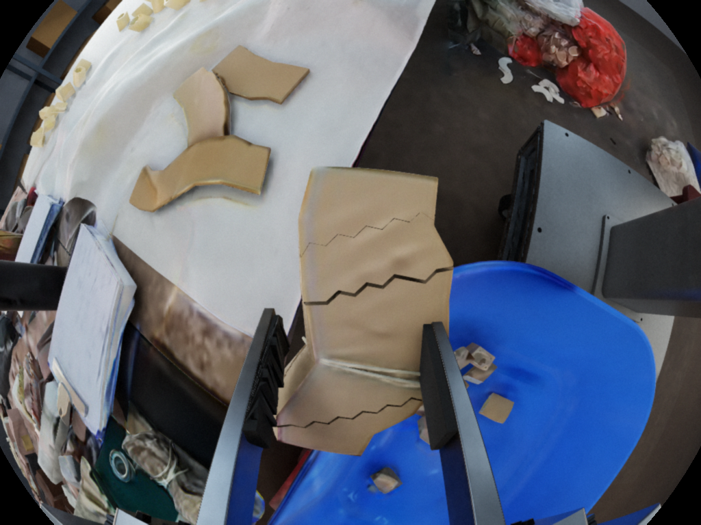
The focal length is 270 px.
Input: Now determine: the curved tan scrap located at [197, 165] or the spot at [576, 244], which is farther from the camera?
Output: spot at [576, 244]
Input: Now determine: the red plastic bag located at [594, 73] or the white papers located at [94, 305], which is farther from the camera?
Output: red plastic bag
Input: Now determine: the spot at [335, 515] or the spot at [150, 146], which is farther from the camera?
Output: spot at [335, 515]
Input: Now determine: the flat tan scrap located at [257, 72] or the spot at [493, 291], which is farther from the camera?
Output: spot at [493, 291]
